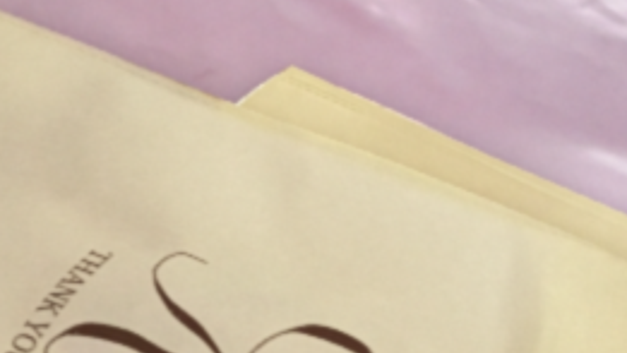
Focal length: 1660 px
Seen from the camera, the point at column 3, row 258 lies at a depth of 56.1 cm.
The estimated depth of the point at column 498, row 234 from the camera is 59.8 cm.
The distance of the point at column 260, row 301 from the point at column 222, row 289 is about 1.4 cm.
Relative to the camera, the point at column 222, row 289 sits at a depth of 56.3 cm.
